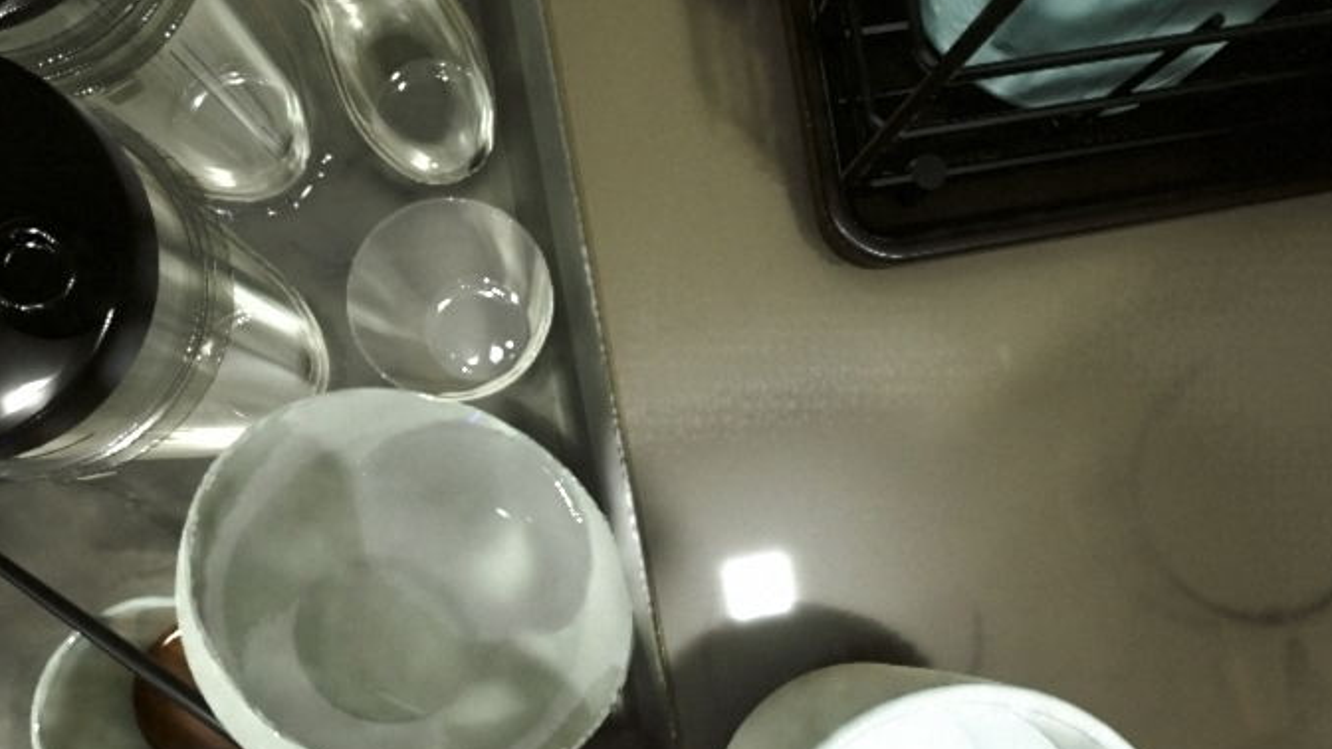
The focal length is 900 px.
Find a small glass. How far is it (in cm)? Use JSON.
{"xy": [450, 282], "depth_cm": 39.5}
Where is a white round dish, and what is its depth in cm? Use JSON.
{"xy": [357, 631], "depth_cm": 35.8}
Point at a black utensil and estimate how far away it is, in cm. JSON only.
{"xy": [84, 621], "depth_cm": 32.4}
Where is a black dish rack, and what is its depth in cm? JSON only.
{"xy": [1323, 127], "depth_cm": 24.6}
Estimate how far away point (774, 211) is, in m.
0.236
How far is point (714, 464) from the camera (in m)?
0.234
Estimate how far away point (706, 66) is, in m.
0.234
